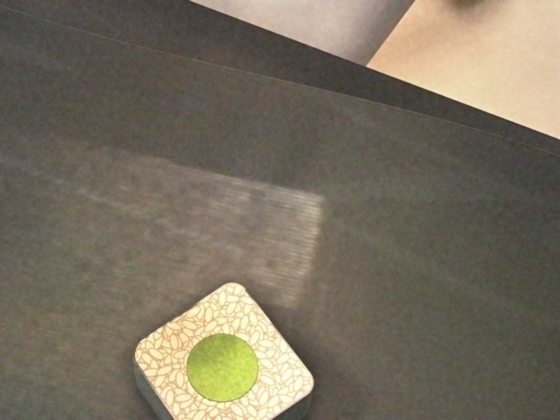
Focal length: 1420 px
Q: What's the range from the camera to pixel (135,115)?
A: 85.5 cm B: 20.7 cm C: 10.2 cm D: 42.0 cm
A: D
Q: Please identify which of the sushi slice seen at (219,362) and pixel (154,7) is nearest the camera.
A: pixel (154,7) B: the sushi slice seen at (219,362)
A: B
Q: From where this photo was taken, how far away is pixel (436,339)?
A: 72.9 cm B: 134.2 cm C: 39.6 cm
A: C
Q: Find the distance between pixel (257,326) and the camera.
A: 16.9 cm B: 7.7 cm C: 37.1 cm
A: C
